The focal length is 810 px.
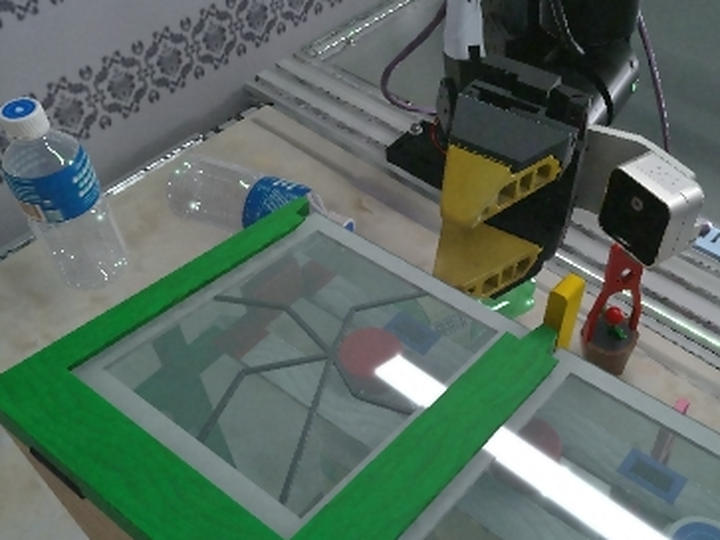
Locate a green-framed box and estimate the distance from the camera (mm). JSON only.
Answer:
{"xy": [143, 503], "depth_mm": 272}

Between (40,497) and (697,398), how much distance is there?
1.642ft

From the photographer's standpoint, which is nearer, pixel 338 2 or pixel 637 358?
pixel 637 358

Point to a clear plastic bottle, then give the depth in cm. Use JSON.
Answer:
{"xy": [76, 227], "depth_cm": 69.5}

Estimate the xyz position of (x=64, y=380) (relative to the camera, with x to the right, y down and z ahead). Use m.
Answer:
(-0.109, 0.041, 0.314)

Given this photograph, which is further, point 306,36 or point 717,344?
point 306,36

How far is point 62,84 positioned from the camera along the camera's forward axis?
32.01 inches

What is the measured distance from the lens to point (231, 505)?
0.271 metres

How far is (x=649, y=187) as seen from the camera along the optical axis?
0.373m

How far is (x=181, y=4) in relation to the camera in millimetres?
865

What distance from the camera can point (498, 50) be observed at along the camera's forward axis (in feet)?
1.714

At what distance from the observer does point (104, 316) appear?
0.340 metres

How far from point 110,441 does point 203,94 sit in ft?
2.299

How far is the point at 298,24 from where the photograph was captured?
3.255 feet

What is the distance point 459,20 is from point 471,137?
0.337m

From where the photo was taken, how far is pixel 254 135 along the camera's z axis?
890 millimetres

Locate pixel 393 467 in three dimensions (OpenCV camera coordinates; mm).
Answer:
(12, 69, 281)

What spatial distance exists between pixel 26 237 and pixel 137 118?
0.556 ft

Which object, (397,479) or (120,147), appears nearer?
(397,479)
